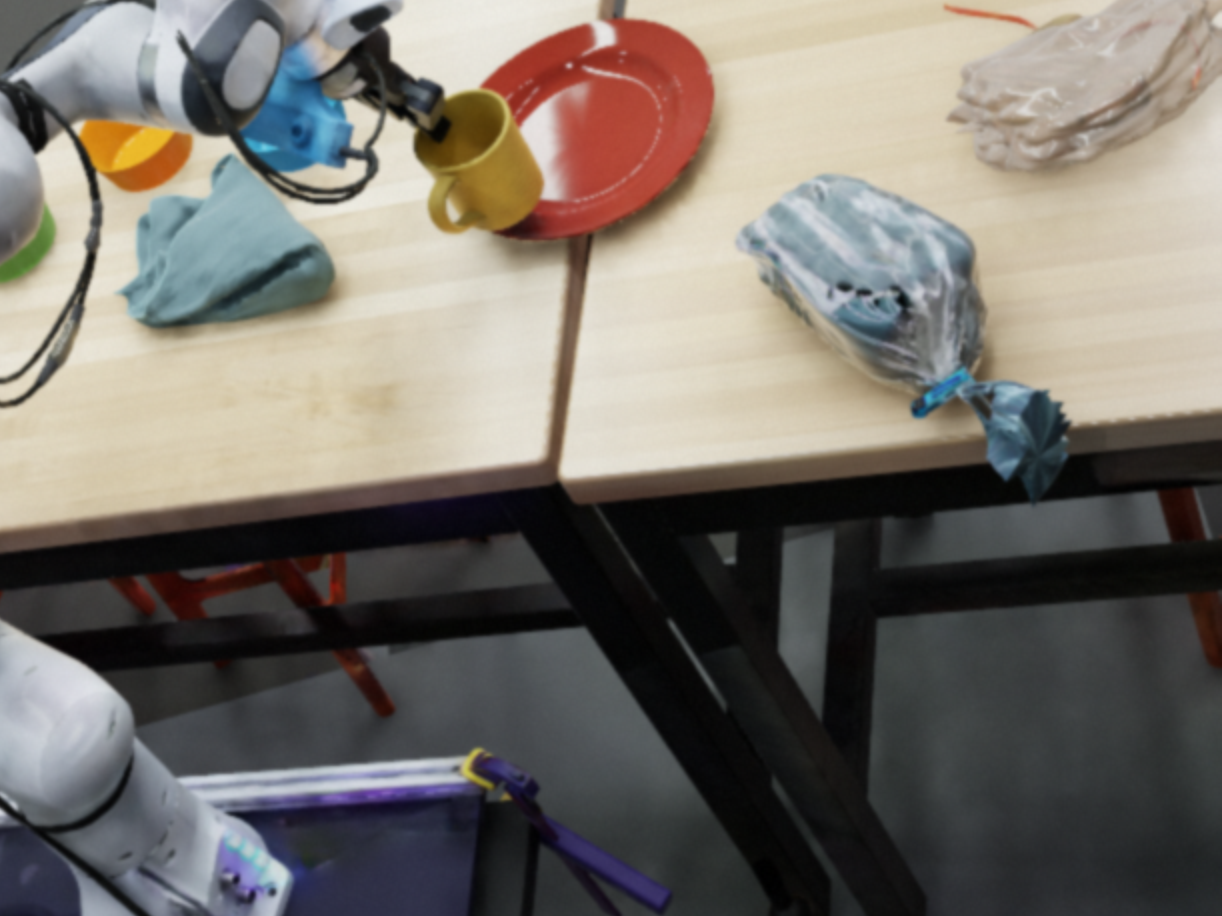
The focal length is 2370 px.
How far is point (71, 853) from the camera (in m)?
1.887
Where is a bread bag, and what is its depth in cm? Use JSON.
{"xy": [861, 239], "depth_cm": 181.2}
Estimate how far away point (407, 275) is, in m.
2.142
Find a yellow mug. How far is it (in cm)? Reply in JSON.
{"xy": [499, 155], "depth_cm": 198.9}
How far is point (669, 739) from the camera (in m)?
2.320
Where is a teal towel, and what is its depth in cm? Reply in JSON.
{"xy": [179, 265], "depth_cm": 221.8}
